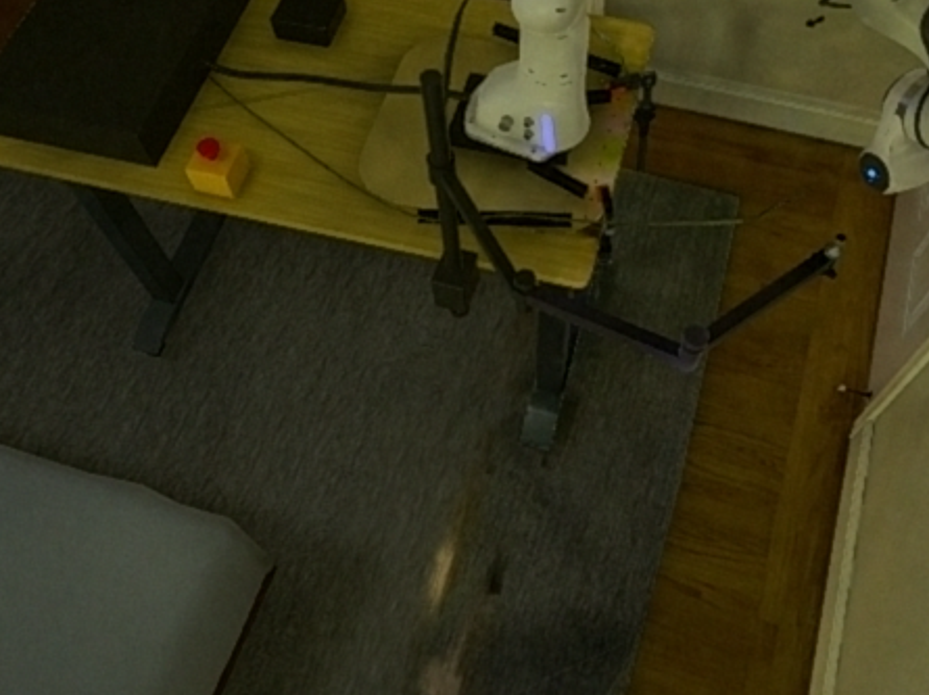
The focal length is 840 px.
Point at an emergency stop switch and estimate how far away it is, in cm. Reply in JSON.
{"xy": [207, 163], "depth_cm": 148.1}
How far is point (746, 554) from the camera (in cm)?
200.2
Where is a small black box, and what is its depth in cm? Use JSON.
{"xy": [299, 3], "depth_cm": 166.2}
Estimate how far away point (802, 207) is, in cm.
244.6
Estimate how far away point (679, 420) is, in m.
2.154
